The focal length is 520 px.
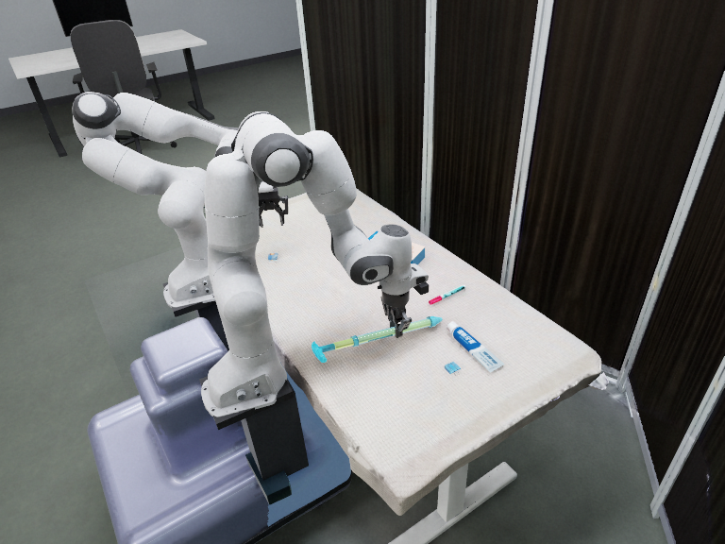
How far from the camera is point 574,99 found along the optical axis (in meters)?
1.763

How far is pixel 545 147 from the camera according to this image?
1906 millimetres

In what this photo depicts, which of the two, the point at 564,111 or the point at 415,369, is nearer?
the point at 415,369

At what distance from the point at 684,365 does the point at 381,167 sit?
1530 millimetres

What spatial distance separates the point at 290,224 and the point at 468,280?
765 mm

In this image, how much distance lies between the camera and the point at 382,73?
90.51 inches

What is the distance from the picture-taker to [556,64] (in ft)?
5.706

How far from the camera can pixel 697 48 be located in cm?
150.3

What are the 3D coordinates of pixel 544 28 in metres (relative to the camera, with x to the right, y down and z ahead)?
(0.593, -0.793, 1.701)

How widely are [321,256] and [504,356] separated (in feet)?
2.496

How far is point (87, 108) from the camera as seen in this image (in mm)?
1412

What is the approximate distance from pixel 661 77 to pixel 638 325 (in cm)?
93.9

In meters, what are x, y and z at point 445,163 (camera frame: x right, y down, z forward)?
(0.381, -0.499, 2.408)

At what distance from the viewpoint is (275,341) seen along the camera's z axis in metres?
1.557

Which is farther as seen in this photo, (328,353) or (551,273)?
(551,273)

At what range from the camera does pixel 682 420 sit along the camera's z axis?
1650 mm

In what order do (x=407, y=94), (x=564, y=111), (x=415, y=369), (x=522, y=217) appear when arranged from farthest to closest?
(x=407, y=94) > (x=522, y=217) > (x=564, y=111) > (x=415, y=369)
